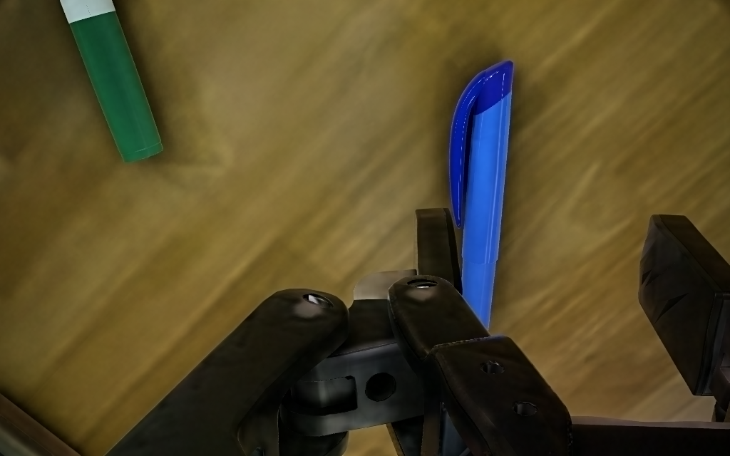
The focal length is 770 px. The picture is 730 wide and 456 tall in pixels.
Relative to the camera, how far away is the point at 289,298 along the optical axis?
12.1 cm

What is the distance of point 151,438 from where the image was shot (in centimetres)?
9.1

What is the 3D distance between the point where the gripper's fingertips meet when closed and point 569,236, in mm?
84

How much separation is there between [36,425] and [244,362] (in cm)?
21.9

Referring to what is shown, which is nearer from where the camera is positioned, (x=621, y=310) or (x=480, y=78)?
(x=480, y=78)

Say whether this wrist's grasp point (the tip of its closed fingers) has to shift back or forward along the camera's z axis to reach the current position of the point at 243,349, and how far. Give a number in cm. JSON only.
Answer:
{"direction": "back", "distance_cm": 6.3}

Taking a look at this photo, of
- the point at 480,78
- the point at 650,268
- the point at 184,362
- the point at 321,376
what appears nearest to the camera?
the point at 321,376

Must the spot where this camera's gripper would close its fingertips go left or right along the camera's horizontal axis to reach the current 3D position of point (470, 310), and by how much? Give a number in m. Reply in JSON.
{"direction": "left", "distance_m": 0.022}

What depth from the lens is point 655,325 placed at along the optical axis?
16.0 centimetres

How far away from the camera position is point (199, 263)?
265mm

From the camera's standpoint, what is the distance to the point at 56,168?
0.844ft

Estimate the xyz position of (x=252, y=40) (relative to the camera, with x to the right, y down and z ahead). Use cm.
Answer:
(-3.5, -5.8, 23.7)

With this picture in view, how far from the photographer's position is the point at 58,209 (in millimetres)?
262

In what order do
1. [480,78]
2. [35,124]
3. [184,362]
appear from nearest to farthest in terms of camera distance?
[480,78]
[35,124]
[184,362]

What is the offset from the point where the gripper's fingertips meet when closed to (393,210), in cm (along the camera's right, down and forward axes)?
(-2.9, -1.0, 8.1)

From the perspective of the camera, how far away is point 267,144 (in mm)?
249

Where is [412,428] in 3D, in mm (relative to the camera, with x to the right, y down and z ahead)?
(8, 34, 129)

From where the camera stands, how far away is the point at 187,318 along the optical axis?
0.273 meters

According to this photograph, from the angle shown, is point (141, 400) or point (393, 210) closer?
point (393, 210)

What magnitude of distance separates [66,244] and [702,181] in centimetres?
21.3

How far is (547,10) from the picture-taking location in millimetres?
227

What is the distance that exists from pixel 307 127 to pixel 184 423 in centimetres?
16.2

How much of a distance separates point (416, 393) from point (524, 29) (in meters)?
0.140

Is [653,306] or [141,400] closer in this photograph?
[653,306]

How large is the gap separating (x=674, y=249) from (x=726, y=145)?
4.18 inches

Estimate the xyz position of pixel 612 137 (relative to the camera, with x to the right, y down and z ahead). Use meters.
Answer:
(0.077, -0.028, 0.239)

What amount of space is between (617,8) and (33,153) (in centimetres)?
19.2
